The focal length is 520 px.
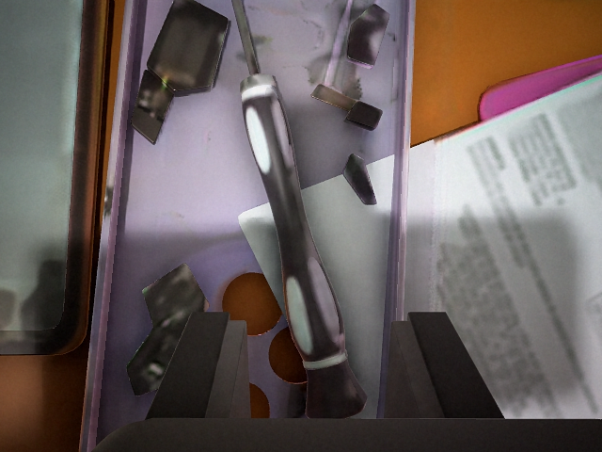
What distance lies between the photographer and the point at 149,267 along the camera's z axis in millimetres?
147

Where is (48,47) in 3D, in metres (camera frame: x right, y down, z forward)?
(-0.070, -0.050, 0.144)

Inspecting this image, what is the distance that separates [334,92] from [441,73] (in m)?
0.040

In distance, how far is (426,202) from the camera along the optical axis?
16.5 cm

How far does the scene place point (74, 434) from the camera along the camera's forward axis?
5.57 inches

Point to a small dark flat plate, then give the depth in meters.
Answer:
(369, 35), 0.165 meters

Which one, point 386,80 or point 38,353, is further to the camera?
point 386,80

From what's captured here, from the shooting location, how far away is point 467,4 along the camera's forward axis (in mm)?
180

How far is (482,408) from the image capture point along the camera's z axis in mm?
67

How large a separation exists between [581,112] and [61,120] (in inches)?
6.63

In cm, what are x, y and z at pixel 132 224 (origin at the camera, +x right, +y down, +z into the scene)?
(-4.8, 0.0, 14.8)

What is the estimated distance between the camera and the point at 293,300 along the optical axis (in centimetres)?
14.4

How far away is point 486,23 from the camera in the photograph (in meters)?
0.181

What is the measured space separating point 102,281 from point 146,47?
0.230 ft

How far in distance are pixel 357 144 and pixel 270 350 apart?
69mm

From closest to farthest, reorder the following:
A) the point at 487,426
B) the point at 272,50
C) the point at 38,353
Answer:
1. the point at 487,426
2. the point at 38,353
3. the point at 272,50

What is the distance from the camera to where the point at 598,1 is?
192mm
